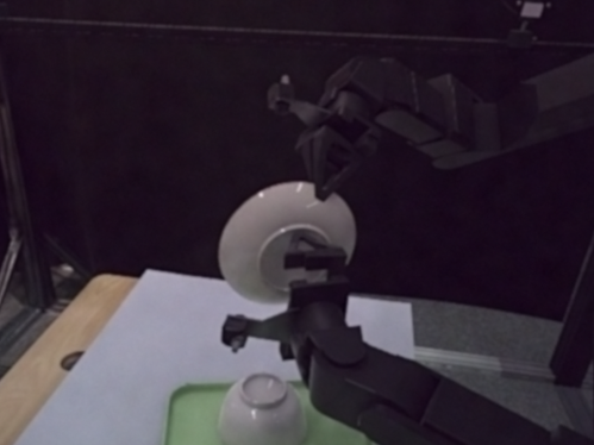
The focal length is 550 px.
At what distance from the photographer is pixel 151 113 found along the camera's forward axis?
73.82 inches

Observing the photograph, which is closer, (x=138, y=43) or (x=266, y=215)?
(x=266, y=215)

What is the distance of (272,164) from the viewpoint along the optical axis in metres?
1.984

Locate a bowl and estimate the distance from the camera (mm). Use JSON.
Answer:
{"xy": [281, 426], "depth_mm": 654}

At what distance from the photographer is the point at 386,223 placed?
2.096 m

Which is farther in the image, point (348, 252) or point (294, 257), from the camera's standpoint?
point (348, 252)

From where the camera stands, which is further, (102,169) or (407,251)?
(407,251)

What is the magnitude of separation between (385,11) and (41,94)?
4.015 ft

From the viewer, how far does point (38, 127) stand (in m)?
2.021

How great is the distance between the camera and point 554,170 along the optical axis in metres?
1.916

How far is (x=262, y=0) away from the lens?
1740mm

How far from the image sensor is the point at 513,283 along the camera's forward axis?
2119mm

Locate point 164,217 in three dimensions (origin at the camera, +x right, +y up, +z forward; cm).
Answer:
(-49.5, 1.8, 205.0)

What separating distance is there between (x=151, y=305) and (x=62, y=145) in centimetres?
128.7

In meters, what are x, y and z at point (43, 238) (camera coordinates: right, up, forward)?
(-0.866, -0.056, 1.861)

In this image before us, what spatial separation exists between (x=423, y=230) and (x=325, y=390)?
1.651 m

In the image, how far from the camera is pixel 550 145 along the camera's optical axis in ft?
6.195

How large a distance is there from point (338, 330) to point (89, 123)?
160.7 centimetres
